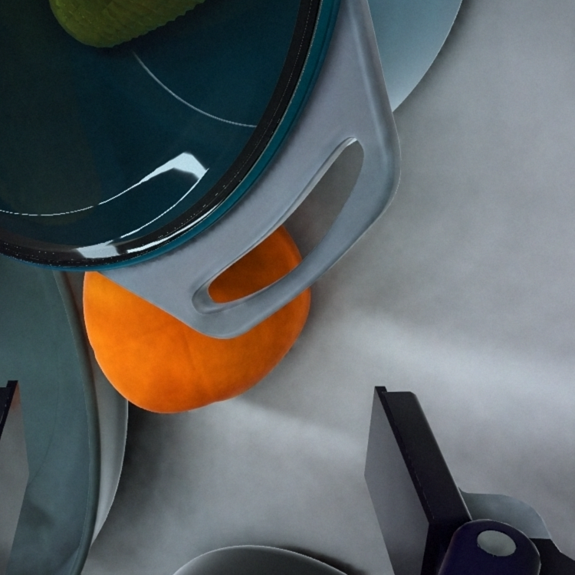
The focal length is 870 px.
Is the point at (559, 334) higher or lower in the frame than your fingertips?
higher
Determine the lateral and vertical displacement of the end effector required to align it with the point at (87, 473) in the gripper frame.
left by 1.3 inches, down by 3.2 inches
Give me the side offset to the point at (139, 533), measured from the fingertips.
left by 0.7 inches
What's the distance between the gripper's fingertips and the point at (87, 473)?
4.8 inches
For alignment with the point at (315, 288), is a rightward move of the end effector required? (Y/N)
Y
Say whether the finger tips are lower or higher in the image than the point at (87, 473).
higher
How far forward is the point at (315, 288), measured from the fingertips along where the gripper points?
2.3 inches
